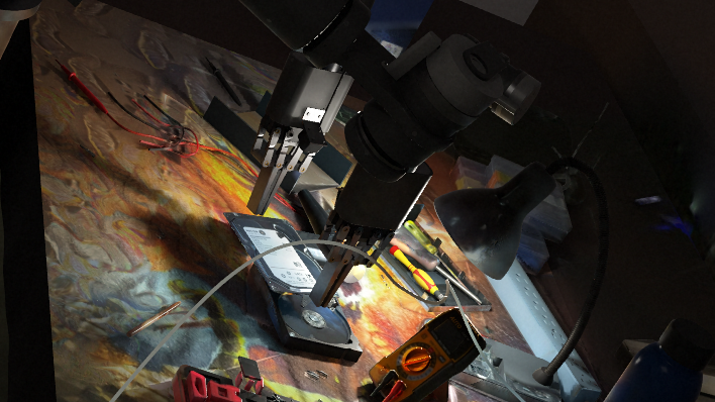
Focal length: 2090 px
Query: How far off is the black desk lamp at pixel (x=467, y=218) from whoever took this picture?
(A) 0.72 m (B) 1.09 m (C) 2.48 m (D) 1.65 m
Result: C
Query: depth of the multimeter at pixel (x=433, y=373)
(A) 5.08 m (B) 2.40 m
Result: B
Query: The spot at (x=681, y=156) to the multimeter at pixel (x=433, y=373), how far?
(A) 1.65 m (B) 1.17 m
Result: B
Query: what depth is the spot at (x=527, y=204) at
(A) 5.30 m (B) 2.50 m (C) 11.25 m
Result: B
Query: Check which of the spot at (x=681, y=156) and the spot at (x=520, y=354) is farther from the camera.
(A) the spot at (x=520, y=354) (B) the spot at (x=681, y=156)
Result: B
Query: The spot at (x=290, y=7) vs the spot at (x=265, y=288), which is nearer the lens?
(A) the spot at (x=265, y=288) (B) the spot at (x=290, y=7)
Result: B
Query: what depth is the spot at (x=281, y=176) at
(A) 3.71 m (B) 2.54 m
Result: B
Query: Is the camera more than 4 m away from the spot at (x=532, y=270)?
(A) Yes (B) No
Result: B
